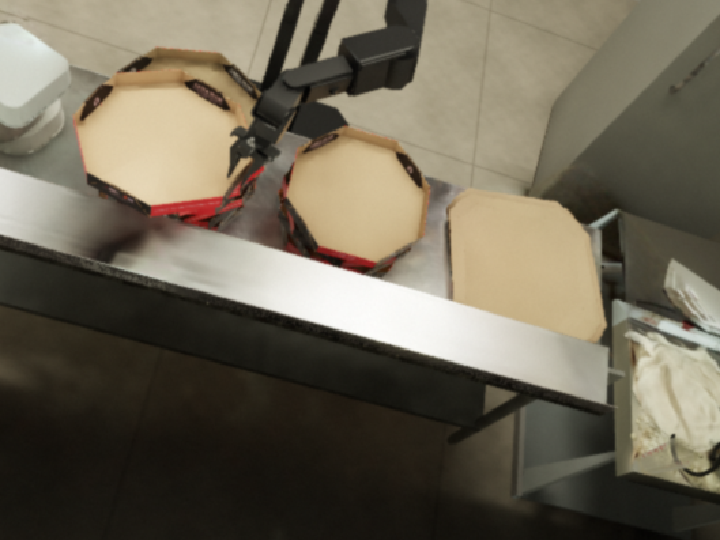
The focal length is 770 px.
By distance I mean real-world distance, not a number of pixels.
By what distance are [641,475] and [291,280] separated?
1261 mm

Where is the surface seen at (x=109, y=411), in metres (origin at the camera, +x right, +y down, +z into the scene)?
(-0.826, 0.466, 2.535)

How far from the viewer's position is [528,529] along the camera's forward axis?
2807mm

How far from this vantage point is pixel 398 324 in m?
1.808

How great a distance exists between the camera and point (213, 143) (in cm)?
168.0

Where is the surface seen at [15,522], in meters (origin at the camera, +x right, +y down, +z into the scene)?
(-1.037, 0.762, 2.316)

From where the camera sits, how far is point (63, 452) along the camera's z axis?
8.005ft

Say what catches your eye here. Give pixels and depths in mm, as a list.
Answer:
- steel shelf (441, 339): 1827 mm
- pizza box (334, 172): 1969 mm
- beige cloth (674, 373): 2437 mm

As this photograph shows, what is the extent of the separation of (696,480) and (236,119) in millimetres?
1715

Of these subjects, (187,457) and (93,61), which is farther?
(93,61)

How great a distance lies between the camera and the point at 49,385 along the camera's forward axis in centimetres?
251.2

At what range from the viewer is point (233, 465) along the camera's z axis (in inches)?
101.71

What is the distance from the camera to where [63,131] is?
193.2cm

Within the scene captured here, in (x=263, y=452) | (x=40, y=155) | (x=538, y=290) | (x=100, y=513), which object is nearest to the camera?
(x=40, y=155)

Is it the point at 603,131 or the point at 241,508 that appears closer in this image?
the point at 241,508

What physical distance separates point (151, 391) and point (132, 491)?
1.094 feet

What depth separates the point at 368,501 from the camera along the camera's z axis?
8.767ft

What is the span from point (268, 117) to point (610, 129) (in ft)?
5.836
